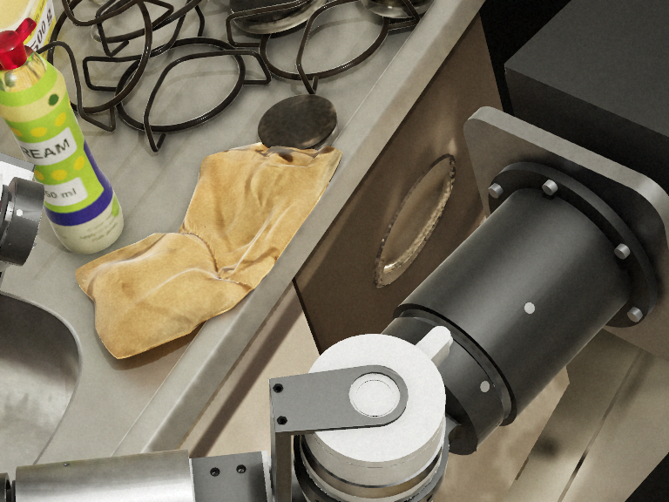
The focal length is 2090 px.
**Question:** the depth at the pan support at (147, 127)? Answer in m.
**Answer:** around 2.02 meters

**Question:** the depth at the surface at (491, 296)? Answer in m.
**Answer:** around 1.50 meters

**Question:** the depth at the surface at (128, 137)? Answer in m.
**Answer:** around 2.08 meters

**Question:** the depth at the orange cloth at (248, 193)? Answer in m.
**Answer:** around 1.95 meters

